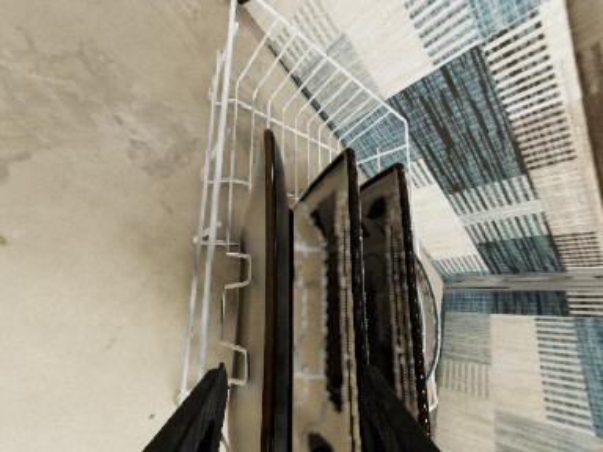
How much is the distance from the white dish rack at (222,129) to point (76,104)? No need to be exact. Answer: Approximately 0.16 meters
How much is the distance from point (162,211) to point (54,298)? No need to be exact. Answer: Approximately 0.11 meters
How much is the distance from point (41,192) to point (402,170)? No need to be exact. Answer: Approximately 0.29 meters
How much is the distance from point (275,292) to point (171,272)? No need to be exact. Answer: Approximately 0.21 meters
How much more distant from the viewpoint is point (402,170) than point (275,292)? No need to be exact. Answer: Approximately 0.08 meters
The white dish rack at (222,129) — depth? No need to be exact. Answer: Approximately 0.21 meters
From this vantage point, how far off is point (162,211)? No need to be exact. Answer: Approximately 0.27 meters
